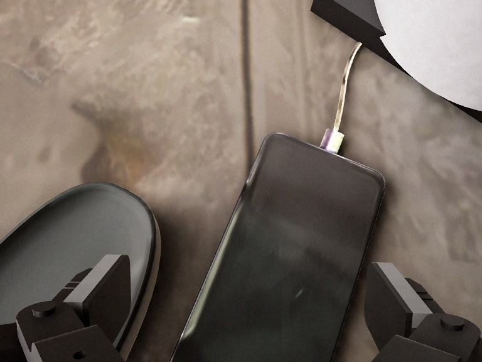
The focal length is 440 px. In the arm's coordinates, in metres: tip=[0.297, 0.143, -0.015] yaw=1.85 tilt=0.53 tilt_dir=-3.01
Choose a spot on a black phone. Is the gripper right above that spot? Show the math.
Black phone: pixel (271, 232)
Where the gripper would land: (236, 294)
Error right in the image ≈ 0.016 m
Error up in the image ≈ 0.031 m
Image right, in the arm's axes = (cos(yaw), sin(yaw)) = (cos(1.85), sin(1.85)) = (-0.276, 0.961)
Image up, in the arm's axes = (-sin(yaw), cos(yaw)) = (-0.961, -0.276)
Move = error right × image right + error up × image up = 0.016 × (-0.276, 0.961) + 0.031 × (-0.961, -0.276) = (-0.034, 0.007) m
Goal = tip + move = (0.297, 0.143) + (-0.034, 0.007) = (0.263, 0.150) m
Length of the move = √((-0.034)² + 0.007²) = 0.035 m
Lined up (within 0.02 m)? 0.035 ≥ 0.02, so no
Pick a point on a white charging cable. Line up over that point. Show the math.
White charging cable: pixel (331, 135)
Where the gripper would land: (236, 294)
Error right in the image ≈ 0.050 m
Error up in the image ≈ 0.088 m
Image right, in the arm's axes = (cos(yaw), sin(yaw)) = (cos(1.85), sin(1.85)) = (-0.276, 0.961)
Image up, in the arm's axes = (-sin(yaw), cos(yaw)) = (-0.961, -0.276)
Move = error right × image right + error up × image up = 0.050 × (-0.276, 0.961) + 0.088 × (-0.961, -0.276) = (-0.098, 0.024) m
Goal = tip + move = (0.297, 0.143) + (-0.098, 0.024) = (0.199, 0.167) m
Length of the move = √((-0.098)² + 0.024²) = 0.101 m
Lined up before moving (within 0.02 m)? 0.101 ≥ 0.02, so no
